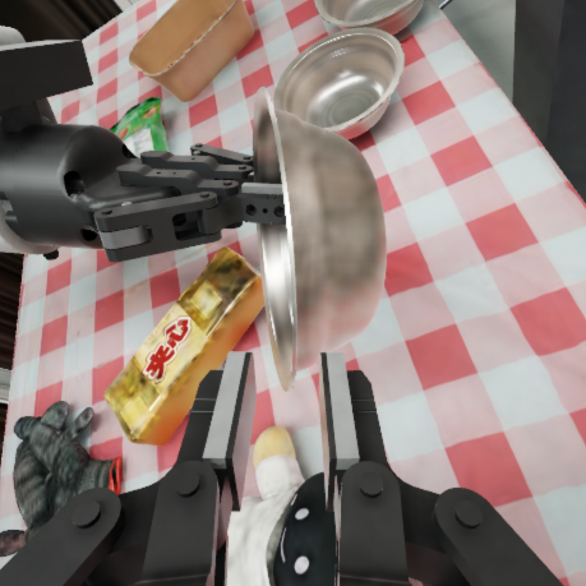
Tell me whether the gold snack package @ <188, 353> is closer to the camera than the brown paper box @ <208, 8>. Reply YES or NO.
YES
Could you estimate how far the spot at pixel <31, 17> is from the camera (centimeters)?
Roughly 75.9 cm.
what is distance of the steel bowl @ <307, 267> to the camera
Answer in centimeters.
14.4 cm from the camera.
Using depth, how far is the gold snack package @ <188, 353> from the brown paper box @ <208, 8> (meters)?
About 0.522 m apart.
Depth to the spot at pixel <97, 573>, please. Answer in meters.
It's 0.087 m away.
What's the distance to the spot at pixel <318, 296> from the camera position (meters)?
Somewhere near 0.149 m.
